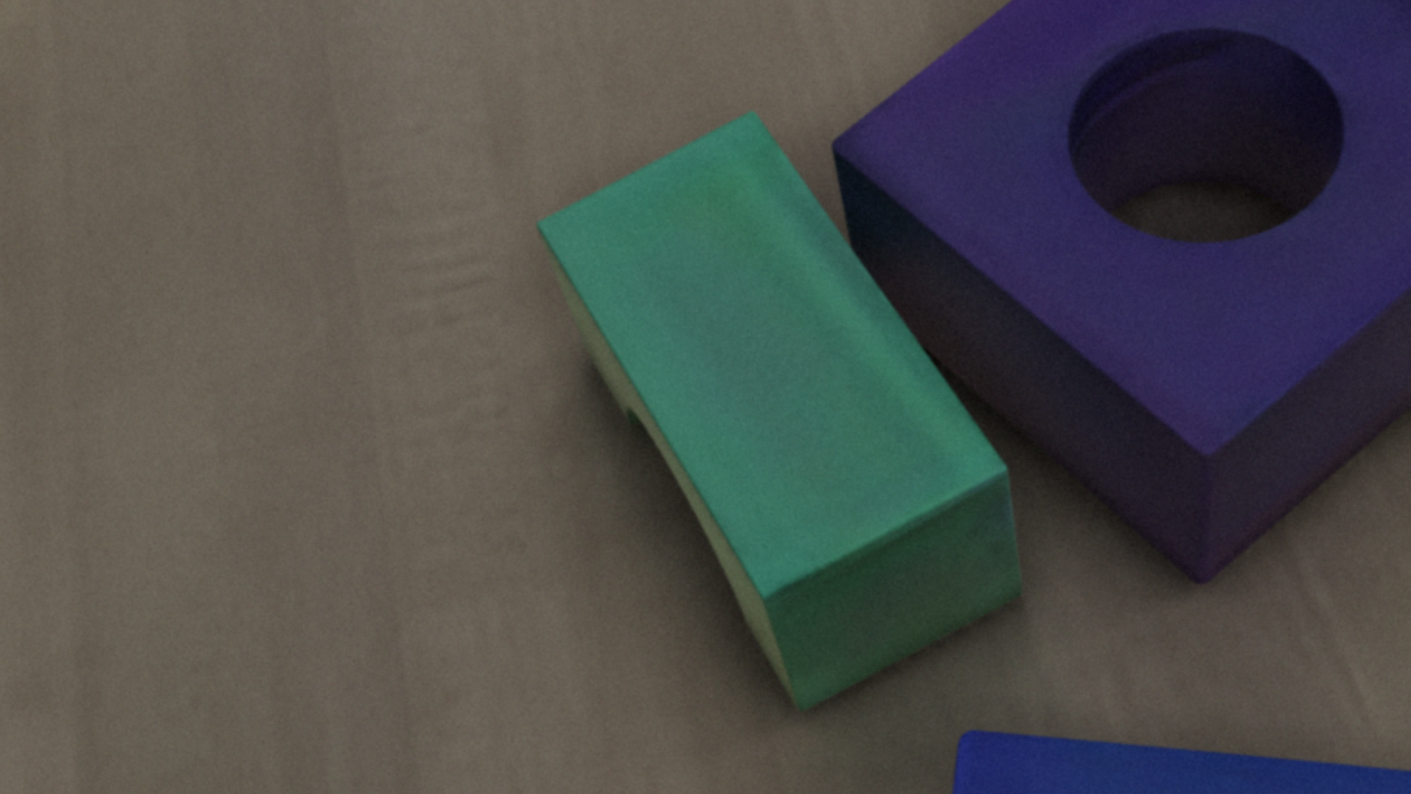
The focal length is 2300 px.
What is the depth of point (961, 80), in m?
0.338
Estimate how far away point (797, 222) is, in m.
0.331
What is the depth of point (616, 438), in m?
0.364
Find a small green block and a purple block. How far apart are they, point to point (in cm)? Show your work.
Small green block: at (838, 470), depth ≈ 30.8 cm
Purple block: at (1285, 39), depth ≈ 33.1 cm
Offset in the image plane ≈ 9.0 cm
Depth offset = 33.1 − 30.8 = 2.3 cm
Distance = √(offset in the image plane² + depth offset²) = √(9.0² + 2.3²) = 9.3 cm
